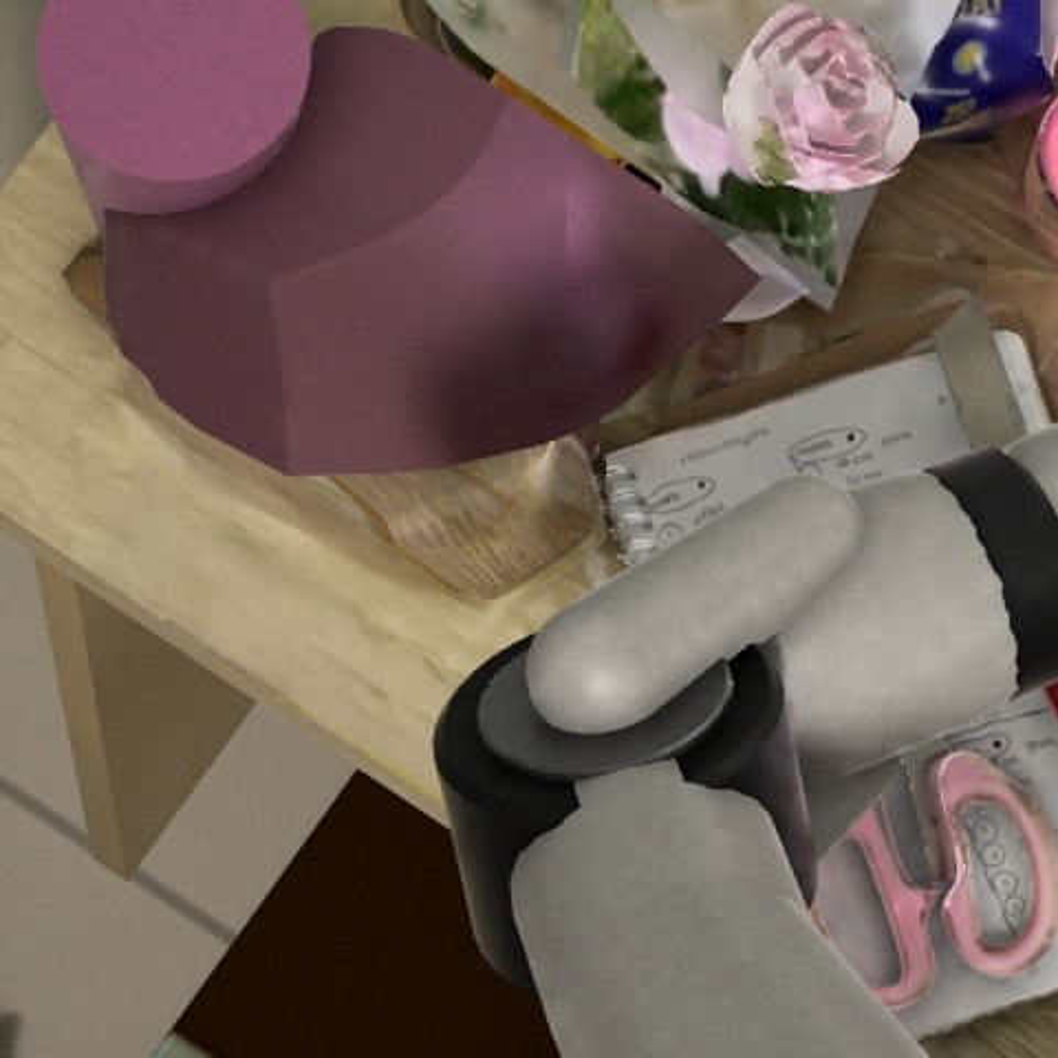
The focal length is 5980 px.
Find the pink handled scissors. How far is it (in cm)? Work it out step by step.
Location: (973, 776)
Edges: (966, 751), (1021, 971)
Size in the image = √((1021 − 966)² + (971 − 751)²) = 227 px
True size ≈ 6.9 cm
Distance from the camera = focal length × true size ÷ size in the image = 5980 × 6.9 ÷ 227 = 181.8 cm
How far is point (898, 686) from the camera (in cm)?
151.0
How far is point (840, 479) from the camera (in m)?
1.844
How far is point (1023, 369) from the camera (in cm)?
185.1
